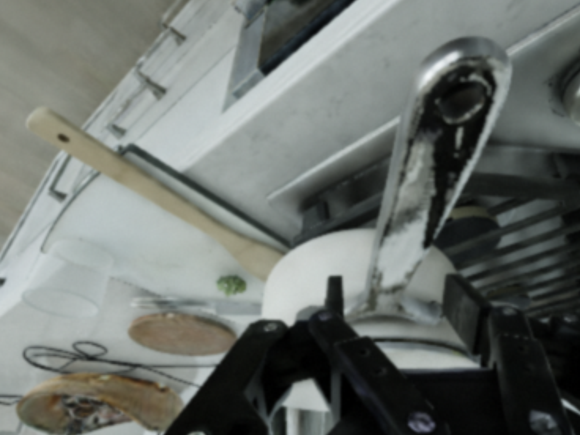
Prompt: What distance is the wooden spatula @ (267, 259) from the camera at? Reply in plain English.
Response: Maybe 41.1 centimetres.

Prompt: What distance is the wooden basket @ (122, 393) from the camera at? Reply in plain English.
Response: Maybe 78.0 centimetres.

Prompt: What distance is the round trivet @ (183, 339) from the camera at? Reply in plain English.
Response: Maybe 62.6 centimetres.

